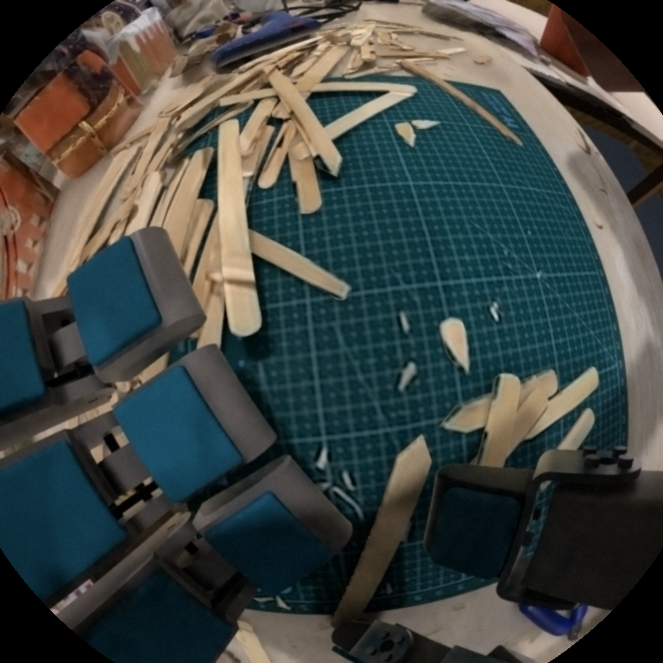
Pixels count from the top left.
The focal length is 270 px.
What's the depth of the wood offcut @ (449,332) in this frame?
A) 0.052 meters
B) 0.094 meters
B) 0.094 meters
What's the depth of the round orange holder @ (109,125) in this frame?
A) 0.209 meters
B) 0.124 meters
B) 0.124 meters
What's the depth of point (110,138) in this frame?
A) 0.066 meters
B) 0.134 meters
B) 0.134 meters
